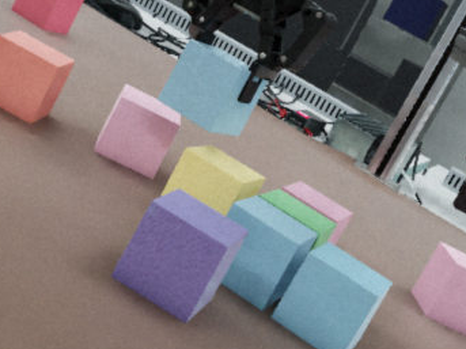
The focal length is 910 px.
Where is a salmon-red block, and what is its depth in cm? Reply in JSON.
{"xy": [36, 71], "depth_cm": 82.6}
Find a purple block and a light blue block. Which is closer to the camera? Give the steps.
Purple block: at (163, 245), depth: about 60.2 cm
Light blue block: at (318, 294), depth: about 67.6 cm
Comparison: 60.2 < 67.6
Answer: purple block
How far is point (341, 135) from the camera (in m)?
1.59
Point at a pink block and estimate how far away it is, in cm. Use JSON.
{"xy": [446, 291], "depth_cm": 89.2}
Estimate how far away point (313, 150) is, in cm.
143.6
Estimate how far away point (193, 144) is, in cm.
107.5
